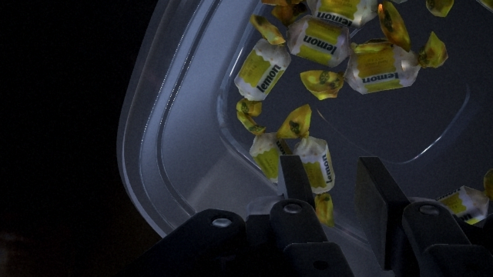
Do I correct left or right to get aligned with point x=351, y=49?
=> right
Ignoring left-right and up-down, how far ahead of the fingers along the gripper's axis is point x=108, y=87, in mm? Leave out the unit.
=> 77
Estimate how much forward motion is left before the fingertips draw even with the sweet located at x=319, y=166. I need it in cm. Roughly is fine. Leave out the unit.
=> 3
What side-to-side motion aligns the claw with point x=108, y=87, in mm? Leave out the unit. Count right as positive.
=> -95
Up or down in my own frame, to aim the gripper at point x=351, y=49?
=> up
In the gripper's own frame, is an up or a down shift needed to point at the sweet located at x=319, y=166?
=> down
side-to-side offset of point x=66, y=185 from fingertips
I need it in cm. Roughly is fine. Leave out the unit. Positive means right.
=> -13
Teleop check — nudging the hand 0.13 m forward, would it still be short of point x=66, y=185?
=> no
